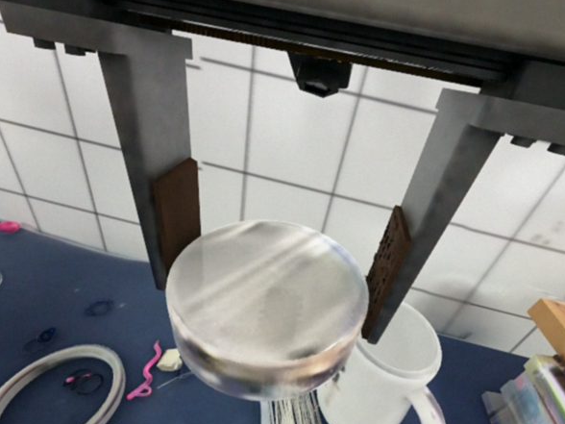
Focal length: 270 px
Is the surface at (105, 49) nearer the camera than the surface at (24, 353), or is it the reverse?
=> the surface at (105, 49)
Depth check: is the shiny round lid at (285, 322) in front of the surface at (278, 248) from the camera's point of view? (Y/N)
=> Y
Give me the depth of the surface at (429, 370).
=> around 16.5 cm
Give me the range from the camera to the surface at (181, 195).
=> around 10.3 cm
